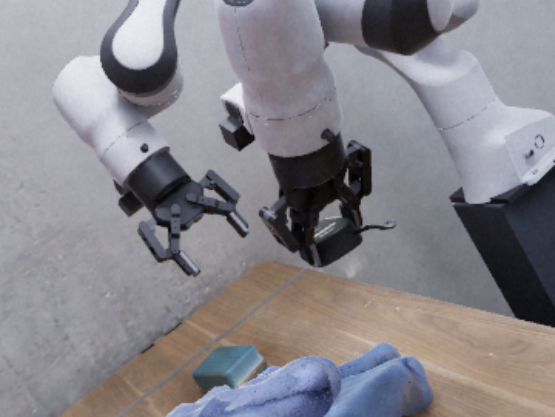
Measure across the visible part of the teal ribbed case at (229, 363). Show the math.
Real size ≈ 10.4 cm
Endpoints: (205, 389), (249, 344)
Size in the image = √((249 − 205)² + (389 − 344)²) = 63 px
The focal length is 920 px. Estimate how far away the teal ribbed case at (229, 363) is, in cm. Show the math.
Distance from the camera = focal length × real size ÷ size in the image = 920 × 10.4 ÷ 63 = 151.9 cm
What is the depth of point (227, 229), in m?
1.930
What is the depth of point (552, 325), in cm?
160.9
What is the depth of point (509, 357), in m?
1.095
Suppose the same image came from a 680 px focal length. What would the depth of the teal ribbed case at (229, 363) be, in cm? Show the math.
Distance from the camera = focal length × real size ÷ size in the image = 680 × 10.4 ÷ 63 = 112.3 cm
